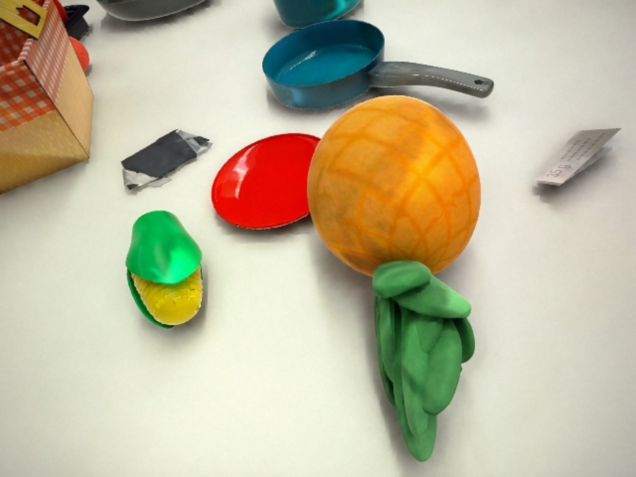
How far is the small red plate near (265, 180) to the toy pineapple near (404, 162)? 5.9 inches
Say the depth of the toy pineapple near (404, 162). 6.2 inches
Range to the toy corn near (169, 290)? 7.8 inches
camera to the small red plate near (265, 180) distance pls 11.2 inches
Does the small teal pan near (355, 58) lie beyond 10 inches of the camera? Write 1 for yes and 0 for no. 1
